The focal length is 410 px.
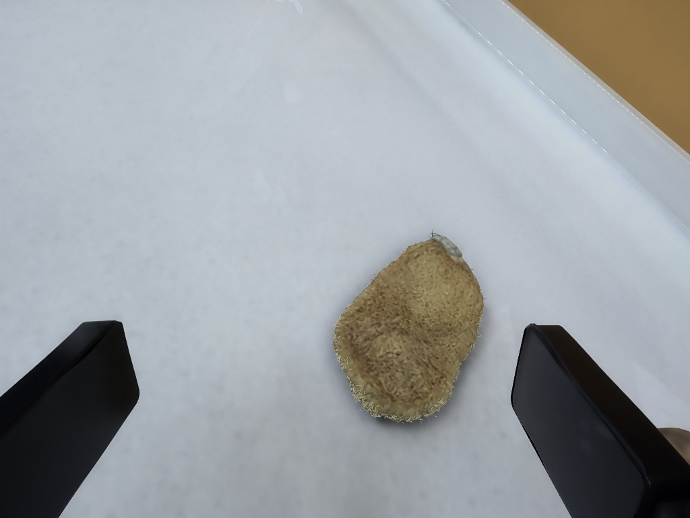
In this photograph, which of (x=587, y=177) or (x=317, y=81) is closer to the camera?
(x=317, y=81)

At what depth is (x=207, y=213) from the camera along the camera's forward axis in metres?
0.27

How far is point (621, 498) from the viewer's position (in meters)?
0.06

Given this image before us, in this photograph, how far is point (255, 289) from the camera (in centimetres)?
25.0

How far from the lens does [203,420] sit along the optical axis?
0.659ft

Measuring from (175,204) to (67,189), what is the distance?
0.06 meters

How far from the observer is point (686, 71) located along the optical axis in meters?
0.42

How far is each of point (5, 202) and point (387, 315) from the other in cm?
23.2

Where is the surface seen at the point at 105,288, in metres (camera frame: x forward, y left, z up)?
(0.224, 0.132, -0.016)

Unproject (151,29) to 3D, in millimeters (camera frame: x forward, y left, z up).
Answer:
(366, 175, 207)

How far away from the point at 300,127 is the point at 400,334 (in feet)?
0.67

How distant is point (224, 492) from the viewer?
18.7cm

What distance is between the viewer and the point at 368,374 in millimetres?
221

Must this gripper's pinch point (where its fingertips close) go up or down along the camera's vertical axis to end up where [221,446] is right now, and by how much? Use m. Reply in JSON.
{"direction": "down", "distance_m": 0.075}

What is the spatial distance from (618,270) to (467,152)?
17.4cm

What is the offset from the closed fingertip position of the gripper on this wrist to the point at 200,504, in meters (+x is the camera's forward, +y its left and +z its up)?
(0.081, 0.060, -0.093)

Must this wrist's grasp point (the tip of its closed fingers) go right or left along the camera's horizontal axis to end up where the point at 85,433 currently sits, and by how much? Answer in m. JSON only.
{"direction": "left", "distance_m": 0.042}

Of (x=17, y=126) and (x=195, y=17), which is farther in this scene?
(x=195, y=17)

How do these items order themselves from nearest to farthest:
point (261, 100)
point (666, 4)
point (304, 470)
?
1. point (304, 470)
2. point (261, 100)
3. point (666, 4)

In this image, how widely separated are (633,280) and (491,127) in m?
0.21

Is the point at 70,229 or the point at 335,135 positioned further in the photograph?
the point at 335,135

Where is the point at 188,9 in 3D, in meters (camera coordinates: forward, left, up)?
(0.401, 0.155, 0.247)

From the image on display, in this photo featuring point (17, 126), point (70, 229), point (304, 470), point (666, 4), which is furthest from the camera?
point (666, 4)

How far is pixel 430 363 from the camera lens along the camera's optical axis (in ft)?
0.77

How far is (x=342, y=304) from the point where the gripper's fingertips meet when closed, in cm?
16.2

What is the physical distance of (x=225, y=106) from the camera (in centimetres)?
33.6

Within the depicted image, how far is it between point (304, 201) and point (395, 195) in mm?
79
